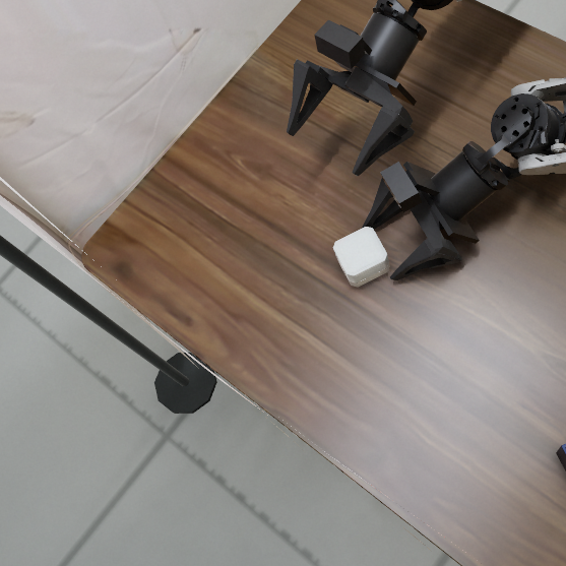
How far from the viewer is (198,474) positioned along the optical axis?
1.609 m

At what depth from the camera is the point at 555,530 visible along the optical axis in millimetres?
760

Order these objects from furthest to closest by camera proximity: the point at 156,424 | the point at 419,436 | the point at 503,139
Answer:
the point at 156,424
the point at 419,436
the point at 503,139

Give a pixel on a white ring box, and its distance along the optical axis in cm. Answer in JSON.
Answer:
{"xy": [358, 268], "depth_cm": 86.4}

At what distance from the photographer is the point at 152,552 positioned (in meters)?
1.571

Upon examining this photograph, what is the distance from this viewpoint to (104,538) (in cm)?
160.3

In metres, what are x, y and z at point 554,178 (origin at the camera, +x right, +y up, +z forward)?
(0.323, 0.125, 0.896)

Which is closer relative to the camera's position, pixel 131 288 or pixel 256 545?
pixel 131 288

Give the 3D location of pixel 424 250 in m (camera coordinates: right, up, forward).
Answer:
(0.154, 0.035, 0.825)

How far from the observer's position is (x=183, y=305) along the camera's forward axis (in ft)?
3.083

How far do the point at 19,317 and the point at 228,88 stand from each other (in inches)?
40.44

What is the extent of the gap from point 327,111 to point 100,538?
1061mm

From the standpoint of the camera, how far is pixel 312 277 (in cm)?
91.6

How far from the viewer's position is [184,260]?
0.962 metres

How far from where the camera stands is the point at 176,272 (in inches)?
37.73

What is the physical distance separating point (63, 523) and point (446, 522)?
1087mm

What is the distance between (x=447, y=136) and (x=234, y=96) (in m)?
0.297

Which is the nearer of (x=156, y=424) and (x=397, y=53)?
(x=397, y=53)
